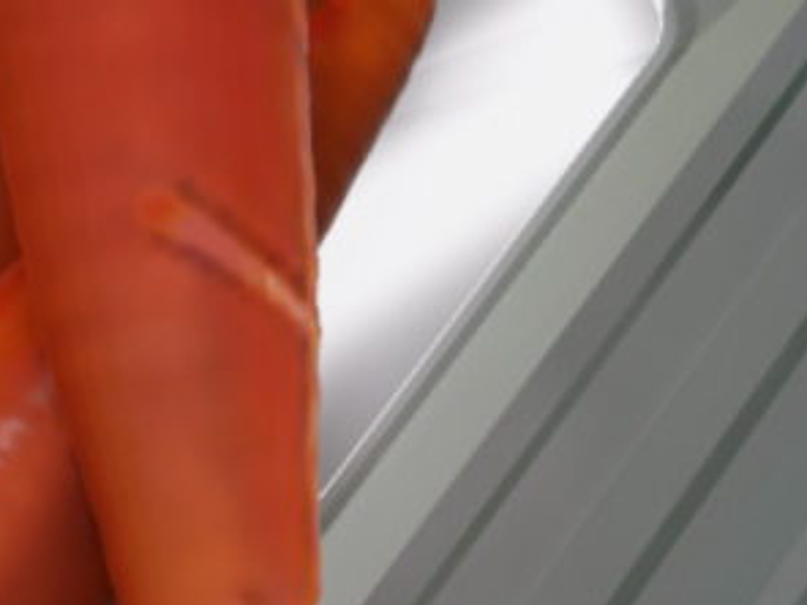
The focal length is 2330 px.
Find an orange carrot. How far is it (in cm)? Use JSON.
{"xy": [186, 331], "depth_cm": 24.8}
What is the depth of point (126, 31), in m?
0.25
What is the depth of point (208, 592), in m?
0.25
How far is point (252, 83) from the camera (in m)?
0.25
